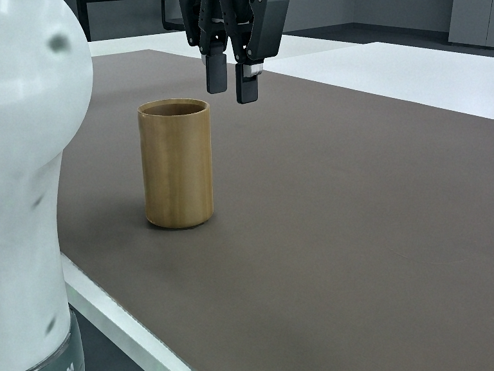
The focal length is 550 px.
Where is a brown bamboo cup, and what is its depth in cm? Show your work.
Position in the image: (180, 175)
Endpoints: (172, 98), (180, 228)
Size in the image = sqrt((180 - 172)**2 + (228 - 98)**2) = 130 px
Physical size ~ 15.3 cm
Distance = focal length * physical size / size in the image = 550 * 15.3 / 130 = 64.7 cm
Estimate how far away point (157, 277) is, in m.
0.54
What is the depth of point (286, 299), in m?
0.50
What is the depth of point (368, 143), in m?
0.90
